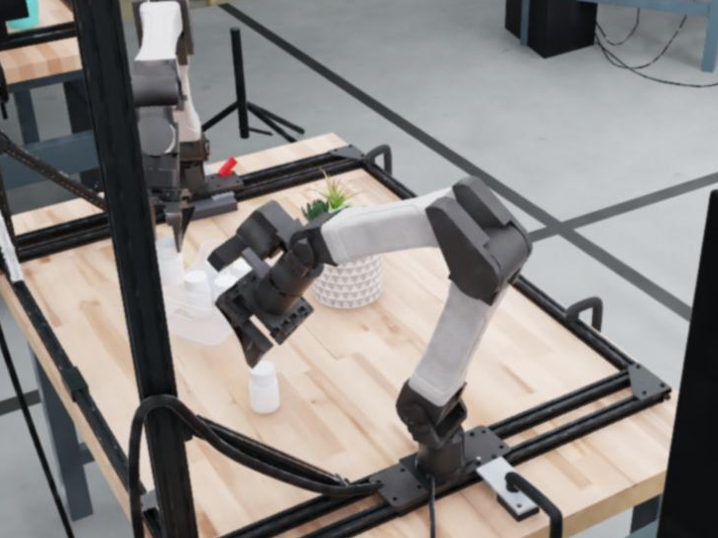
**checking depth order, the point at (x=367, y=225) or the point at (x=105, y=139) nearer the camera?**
point at (x=105, y=139)

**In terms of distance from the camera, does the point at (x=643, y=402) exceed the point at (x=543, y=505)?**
Yes.

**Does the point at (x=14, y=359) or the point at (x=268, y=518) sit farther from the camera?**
point at (x=14, y=359)

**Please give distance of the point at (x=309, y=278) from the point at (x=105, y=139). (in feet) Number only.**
1.5

